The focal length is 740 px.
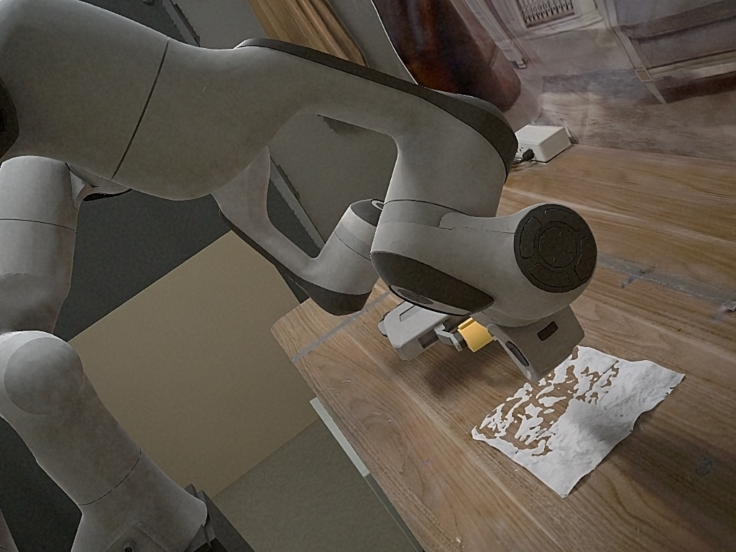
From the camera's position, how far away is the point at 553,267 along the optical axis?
0.558 m

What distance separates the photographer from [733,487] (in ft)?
2.239

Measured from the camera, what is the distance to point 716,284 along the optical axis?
93.4 centimetres

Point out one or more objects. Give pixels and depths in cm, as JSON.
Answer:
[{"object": "white power outlet box", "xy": [548, 147], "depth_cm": 152.5}, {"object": "white tissue paper", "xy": [592, 428], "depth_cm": 82.3}]

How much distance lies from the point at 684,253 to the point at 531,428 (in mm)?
351

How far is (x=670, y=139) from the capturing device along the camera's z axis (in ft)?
4.102

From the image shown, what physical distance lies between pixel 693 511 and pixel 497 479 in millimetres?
227

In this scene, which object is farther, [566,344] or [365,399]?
[365,399]

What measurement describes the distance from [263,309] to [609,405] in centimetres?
201.2

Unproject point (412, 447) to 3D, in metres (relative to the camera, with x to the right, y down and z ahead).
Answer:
(0.060, 0.227, 0.979)

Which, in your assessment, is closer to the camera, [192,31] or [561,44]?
[561,44]

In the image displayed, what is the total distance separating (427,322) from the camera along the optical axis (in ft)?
3.321

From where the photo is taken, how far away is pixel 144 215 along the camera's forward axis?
2.534m

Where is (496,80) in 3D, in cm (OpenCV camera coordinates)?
(29.2, -44.6, 168.4)

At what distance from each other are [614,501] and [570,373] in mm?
224

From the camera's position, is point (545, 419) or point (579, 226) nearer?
point (579, 226)

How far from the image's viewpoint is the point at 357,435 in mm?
1068

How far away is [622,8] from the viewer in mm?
1096
